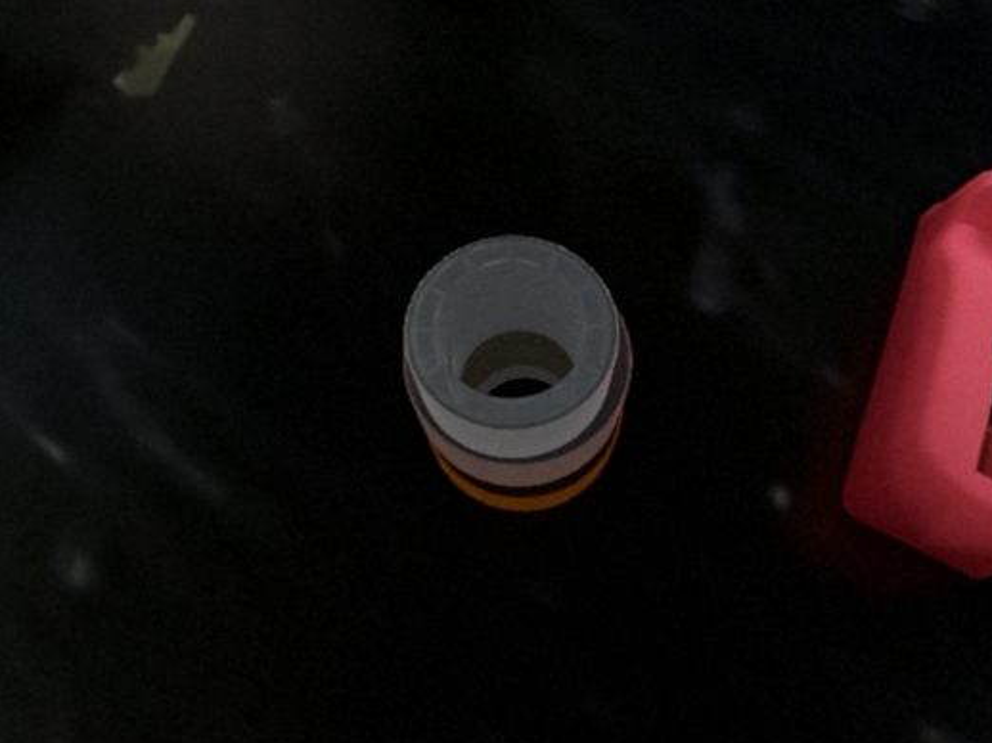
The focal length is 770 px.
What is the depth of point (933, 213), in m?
0.181
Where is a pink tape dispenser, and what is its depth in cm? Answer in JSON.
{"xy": [943, 403], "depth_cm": 13.5}
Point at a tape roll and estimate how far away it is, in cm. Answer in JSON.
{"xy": [541, 496], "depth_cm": 15.6}
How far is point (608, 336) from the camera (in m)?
0.127
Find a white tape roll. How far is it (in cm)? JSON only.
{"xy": [550, 416], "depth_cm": 12.4}
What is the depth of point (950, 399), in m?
0.135
